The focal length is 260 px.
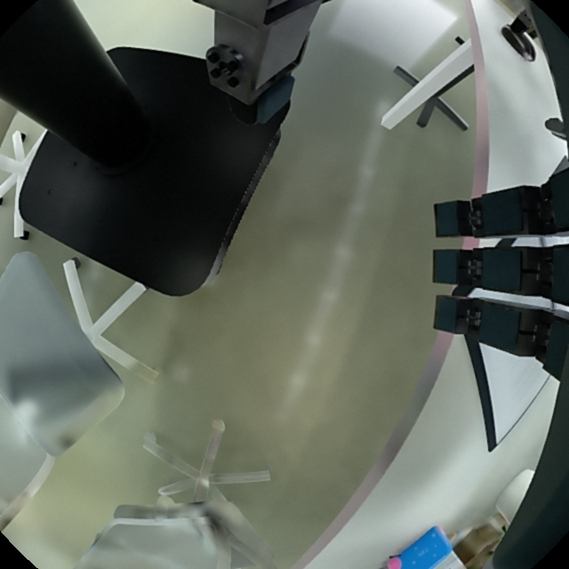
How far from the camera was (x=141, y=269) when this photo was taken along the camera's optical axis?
19.47 inches

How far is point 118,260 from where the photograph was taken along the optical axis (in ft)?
1.590

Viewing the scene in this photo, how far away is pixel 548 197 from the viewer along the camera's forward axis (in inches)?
3.03

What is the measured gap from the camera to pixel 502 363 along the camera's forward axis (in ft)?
0.780

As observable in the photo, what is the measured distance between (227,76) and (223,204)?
0.463 m

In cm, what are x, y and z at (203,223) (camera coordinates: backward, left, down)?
(-50.5, 16.7, -12.5)

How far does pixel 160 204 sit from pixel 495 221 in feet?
1.815

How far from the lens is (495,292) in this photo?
223 mm

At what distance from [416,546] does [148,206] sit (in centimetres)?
89.1

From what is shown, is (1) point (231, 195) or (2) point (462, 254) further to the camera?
(1) point (231, 195)

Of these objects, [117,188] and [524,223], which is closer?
[524,223]

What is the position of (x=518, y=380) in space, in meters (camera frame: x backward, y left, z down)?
(-0.251, -0.343, 0.141)

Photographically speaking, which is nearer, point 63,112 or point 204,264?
point 63,112

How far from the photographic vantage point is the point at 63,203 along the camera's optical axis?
0.446 m

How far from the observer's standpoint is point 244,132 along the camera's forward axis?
0.498 m

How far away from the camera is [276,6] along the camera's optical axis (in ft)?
0.123

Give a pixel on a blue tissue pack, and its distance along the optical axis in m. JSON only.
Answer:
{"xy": [421, 542], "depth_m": 0.265}

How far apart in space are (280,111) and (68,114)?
1.443ft
